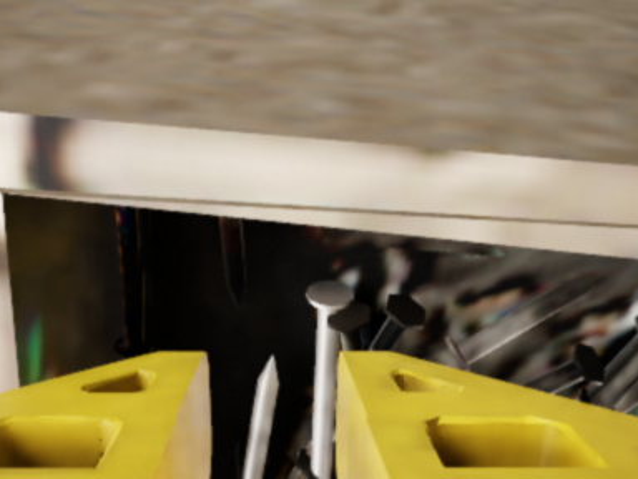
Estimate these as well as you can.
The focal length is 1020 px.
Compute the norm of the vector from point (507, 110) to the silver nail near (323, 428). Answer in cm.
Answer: My estimate is 4.9 centimetres.
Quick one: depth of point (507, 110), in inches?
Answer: Looks like 3.4 inches.
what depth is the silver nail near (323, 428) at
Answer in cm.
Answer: About 12.0 centimetres.
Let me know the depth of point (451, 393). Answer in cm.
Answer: Point (451, 393) sits about 8.5 centimetres away.
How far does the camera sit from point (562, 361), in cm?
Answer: Maybe 12.0 centimetres.
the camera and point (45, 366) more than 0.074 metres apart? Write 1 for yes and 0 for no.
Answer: 1
